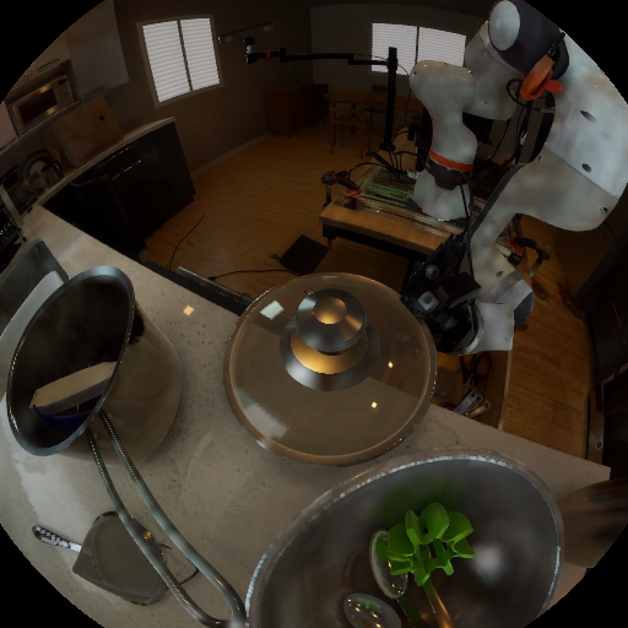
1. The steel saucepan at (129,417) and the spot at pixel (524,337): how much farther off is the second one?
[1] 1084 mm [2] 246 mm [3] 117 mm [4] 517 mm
[1]
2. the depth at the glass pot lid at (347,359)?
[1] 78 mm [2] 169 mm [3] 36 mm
[2]
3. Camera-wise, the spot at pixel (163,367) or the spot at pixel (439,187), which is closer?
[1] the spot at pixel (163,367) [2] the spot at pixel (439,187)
[1]
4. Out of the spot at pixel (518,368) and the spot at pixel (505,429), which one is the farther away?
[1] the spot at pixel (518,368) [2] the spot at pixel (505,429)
[1]
